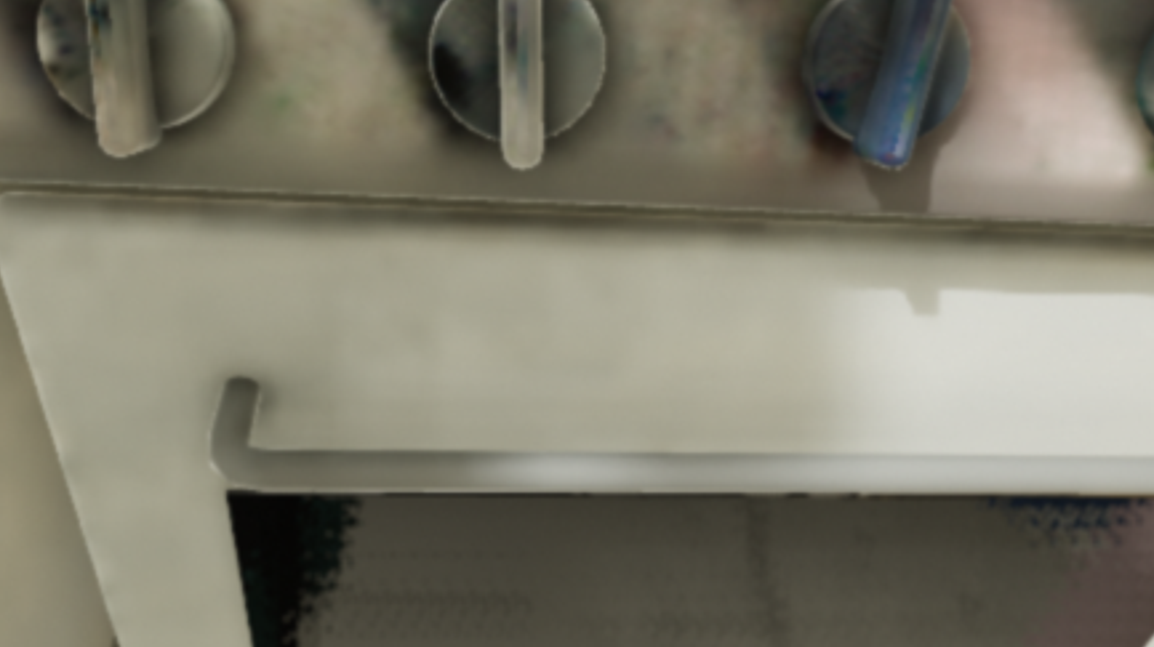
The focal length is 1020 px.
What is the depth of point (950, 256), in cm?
30.4
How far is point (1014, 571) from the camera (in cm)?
40.9
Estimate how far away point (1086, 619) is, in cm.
43.6
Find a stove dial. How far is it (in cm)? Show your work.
Position in the image: (875, 43)
Edges: (802, 80), (969, 55)
Apparent size = sqrt((969 - 802)^2 + (80 - 55)^2) = 169 px
Real size: about 4.0 cm
Depth = focal length * real size / apparent size = 1020 * 4.0 / 169 = 24.1 cm
